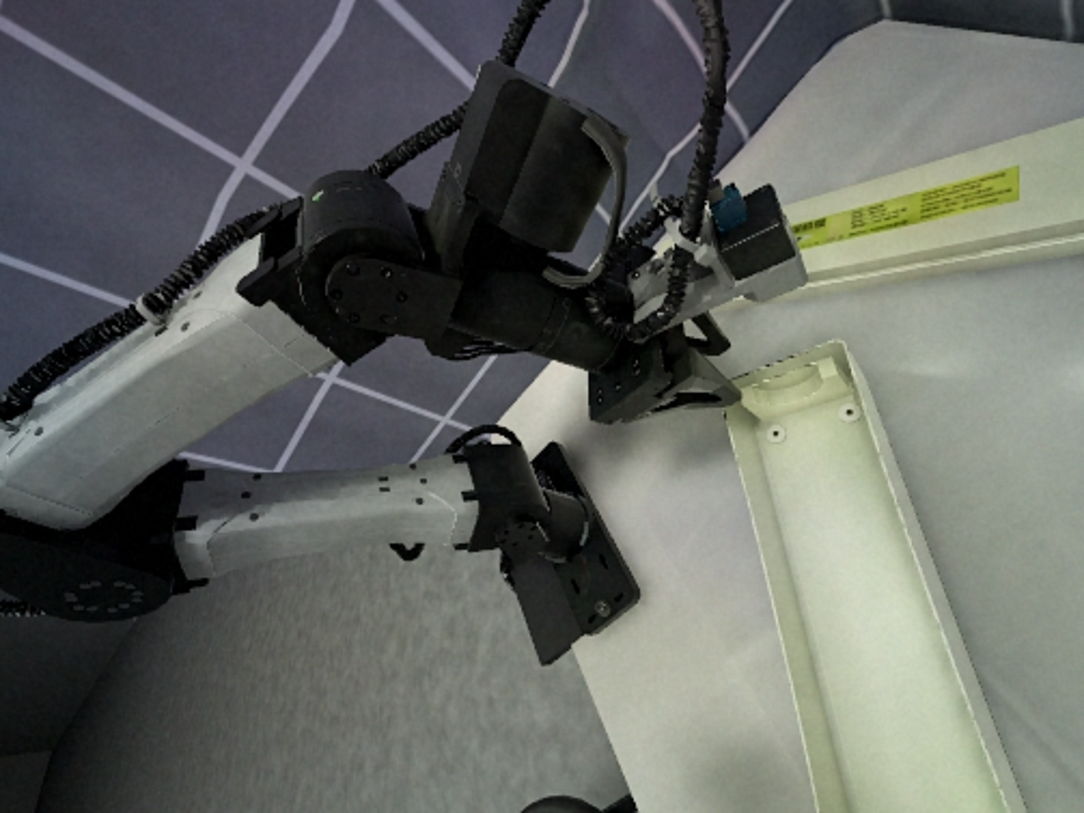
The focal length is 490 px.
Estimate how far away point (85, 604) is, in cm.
28.9
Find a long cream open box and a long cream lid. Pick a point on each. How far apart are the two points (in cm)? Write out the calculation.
Long cream open box: at (880, 635), depth: about 30.7 cm
Long cream lid: at (1001, 188), depth: about 31.3 cm
Gap across the image: about 29.5 cm
Depth gap = 31.3 - 30.7 = 0.6 cm
Total distance = sqrt(gap across the image^2 + depth gap^2) = sqrt(29.5^2 + 0.6^2) = 29.5 cm
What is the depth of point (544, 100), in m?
0.202
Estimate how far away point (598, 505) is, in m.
0.500
